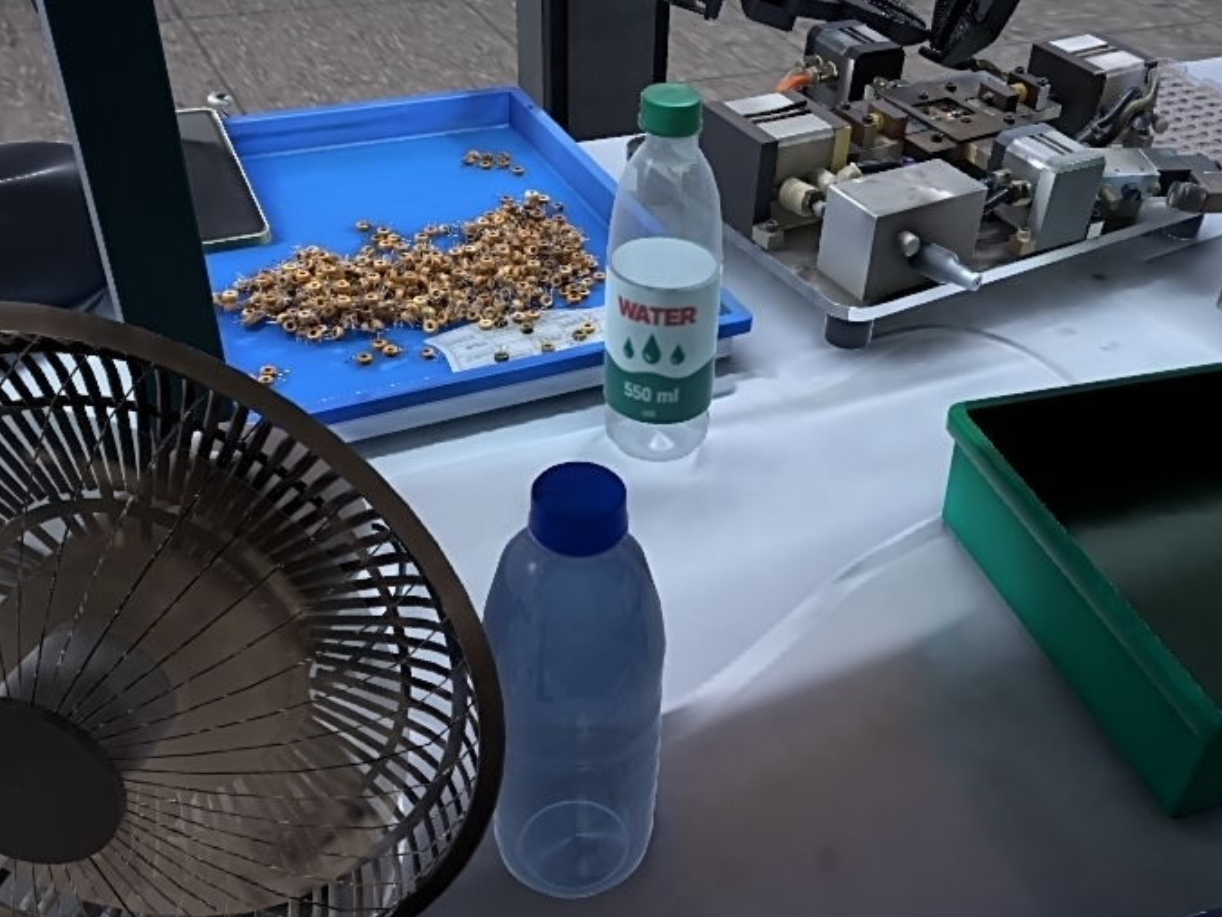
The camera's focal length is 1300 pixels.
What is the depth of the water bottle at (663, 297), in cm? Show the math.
Real size ≈ 6.6 cm
Edge pixels: (605, 294), (719, 301)
Size in the image = √((719 - 605)² + (301 - 294)²) = 114 px
Distance = focal length × real size / size in the image = 1300 × 6.6 / 114 = 75.3 cm
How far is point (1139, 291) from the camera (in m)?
1.043
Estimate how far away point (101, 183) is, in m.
0.572
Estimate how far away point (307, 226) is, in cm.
98.1
